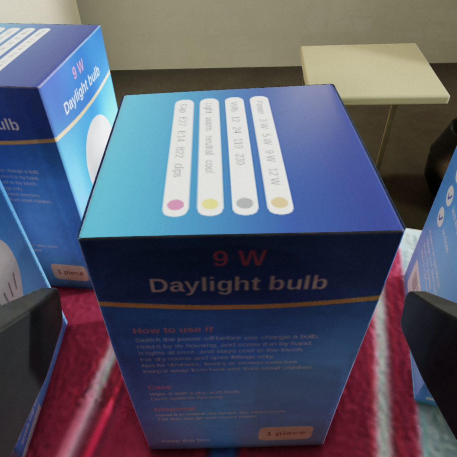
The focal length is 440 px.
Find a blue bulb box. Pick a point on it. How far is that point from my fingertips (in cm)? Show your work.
Where the fingertips would meet: pixel (231, 309), depth ≈ 11.1 cm
Blue bulb box: pixel (227, 188), depth ≈ 10.1 cm
Ahead = object depth − fingertip depth = 10.1 − 11.1 = -1.0 cm
Right of the fingertips ≈ -0.2 cm
Down from the fingertips ≈ -2.9 cm
Total distance = √(ahead² + right² + down²) = √((-1.0)² + (-0.2)² + (-2.9)²) = 3.1 cm
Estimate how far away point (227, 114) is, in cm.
12.7
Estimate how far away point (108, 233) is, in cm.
9.2
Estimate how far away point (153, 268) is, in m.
0.097
